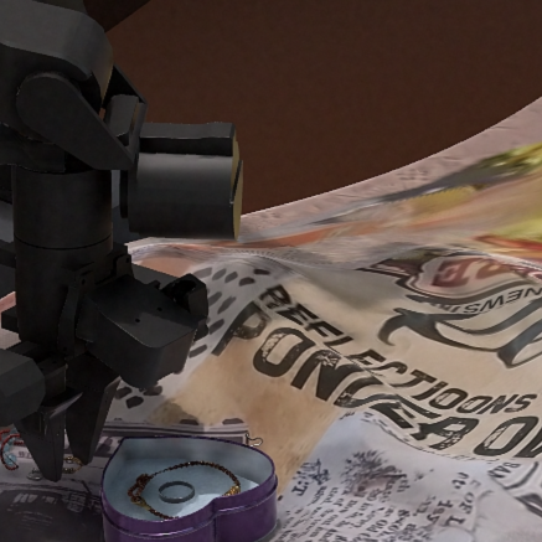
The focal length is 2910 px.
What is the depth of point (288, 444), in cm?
177.2
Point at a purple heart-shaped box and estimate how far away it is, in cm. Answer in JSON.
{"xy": [256, 519], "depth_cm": 169.0}
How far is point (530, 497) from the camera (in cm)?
163.7
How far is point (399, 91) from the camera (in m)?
3.671
